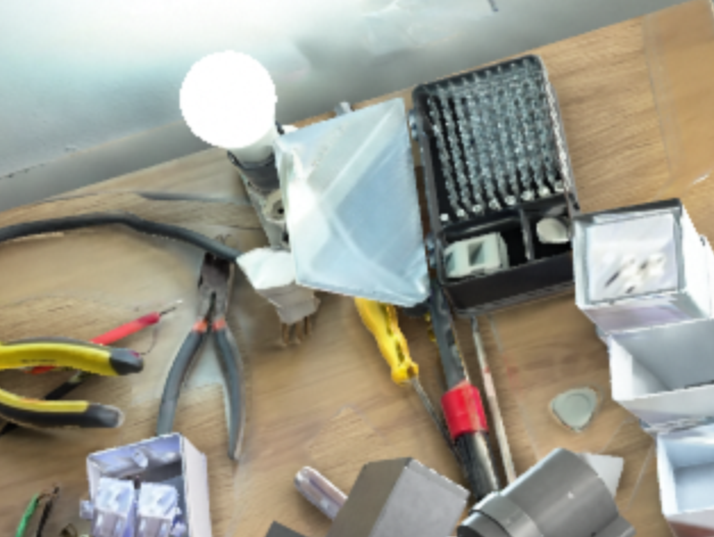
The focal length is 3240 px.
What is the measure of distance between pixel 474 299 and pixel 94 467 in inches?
10.67

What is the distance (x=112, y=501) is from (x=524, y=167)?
1.142 feet

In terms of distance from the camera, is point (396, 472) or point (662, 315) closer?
point (396, 472)

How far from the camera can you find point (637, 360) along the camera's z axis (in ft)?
6.634

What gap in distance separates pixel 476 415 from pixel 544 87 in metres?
0.231

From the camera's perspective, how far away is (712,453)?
202.9 centimetres

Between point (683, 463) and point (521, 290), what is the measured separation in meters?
0.166

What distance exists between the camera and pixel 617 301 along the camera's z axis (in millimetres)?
2009

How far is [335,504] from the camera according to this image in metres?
2.085

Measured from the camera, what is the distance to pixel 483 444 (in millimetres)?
2072

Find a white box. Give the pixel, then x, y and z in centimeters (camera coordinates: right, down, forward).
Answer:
[617,276], at (16.3, 0.5, 202.3)

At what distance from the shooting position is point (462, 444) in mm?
2076

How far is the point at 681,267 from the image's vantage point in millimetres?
2029

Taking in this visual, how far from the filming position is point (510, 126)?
2155 millimetres

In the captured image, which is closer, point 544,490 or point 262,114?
point 544,490

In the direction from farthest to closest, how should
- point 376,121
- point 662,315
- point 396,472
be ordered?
point 376,121 → point 662,315 → point 396,472

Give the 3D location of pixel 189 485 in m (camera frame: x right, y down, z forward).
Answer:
(-0.107, 0.140, 2.088)

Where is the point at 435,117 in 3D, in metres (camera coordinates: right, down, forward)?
(0.053, -0.102, 2.176)

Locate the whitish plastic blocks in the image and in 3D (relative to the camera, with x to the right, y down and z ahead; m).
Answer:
[155, 501], at (-0.128, 0.149, 2.071)
